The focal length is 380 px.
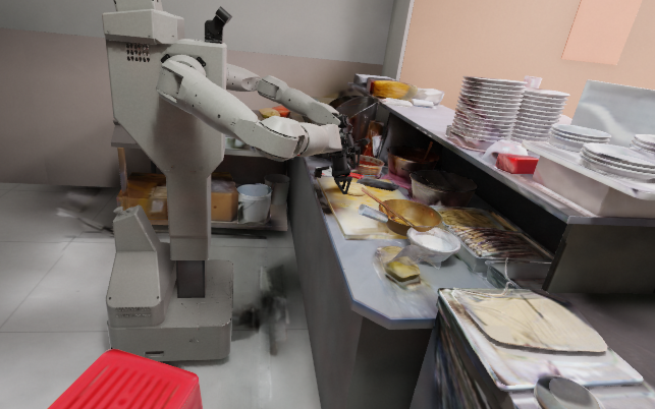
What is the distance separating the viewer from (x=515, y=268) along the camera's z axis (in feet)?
3.888

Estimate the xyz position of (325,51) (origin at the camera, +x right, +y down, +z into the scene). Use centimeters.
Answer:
(-2.4, -124.8, 305.3)

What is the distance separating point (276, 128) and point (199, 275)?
97.6 cm

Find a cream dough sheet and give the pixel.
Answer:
(532, 319)

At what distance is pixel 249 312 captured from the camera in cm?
203.2

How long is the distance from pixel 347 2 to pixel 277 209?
170.6cm

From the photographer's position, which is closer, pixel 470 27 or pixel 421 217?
pixel 421 217

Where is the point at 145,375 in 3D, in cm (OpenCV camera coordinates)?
(-49.5, 46.4, 101.0)

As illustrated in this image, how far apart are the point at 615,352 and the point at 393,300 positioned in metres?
0.467

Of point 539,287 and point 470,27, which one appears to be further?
point 470,27

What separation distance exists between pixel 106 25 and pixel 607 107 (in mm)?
1601

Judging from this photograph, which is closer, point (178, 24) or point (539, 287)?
point (539, 287)

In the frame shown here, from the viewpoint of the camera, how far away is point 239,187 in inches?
106.86

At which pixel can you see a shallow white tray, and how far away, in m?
[591,370], 0.743 m

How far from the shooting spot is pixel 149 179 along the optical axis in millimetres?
2760

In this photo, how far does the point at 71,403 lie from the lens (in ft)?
2.992

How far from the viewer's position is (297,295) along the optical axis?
7.276ft

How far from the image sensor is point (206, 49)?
1265 mm

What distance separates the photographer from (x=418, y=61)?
2852 millimetres
